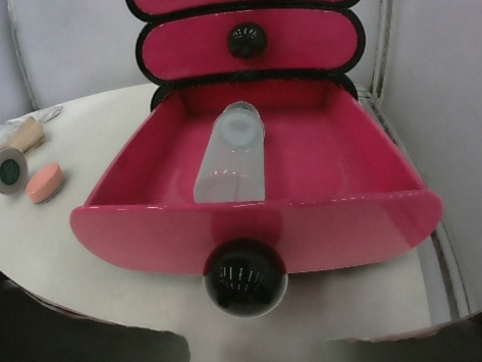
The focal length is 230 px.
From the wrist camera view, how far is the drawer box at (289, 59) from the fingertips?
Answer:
roughly 183 mm
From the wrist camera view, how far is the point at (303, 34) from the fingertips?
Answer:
roughly 192 mm
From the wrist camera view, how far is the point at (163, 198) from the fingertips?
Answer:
roughly 105 mm
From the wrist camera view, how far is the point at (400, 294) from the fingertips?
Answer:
roughly 85 mm
